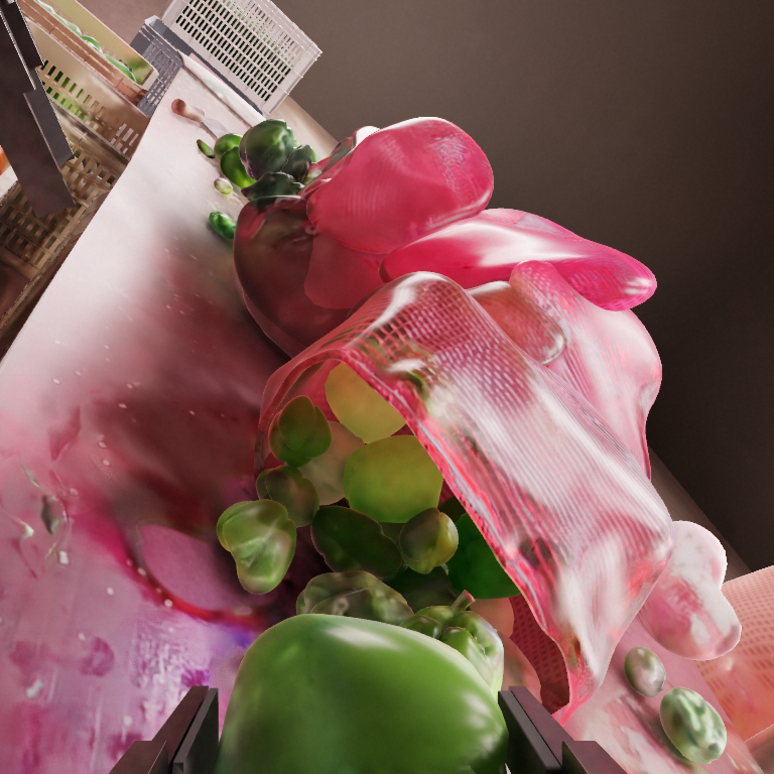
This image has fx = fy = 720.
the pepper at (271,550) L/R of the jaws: left
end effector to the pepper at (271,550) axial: 11.9 in
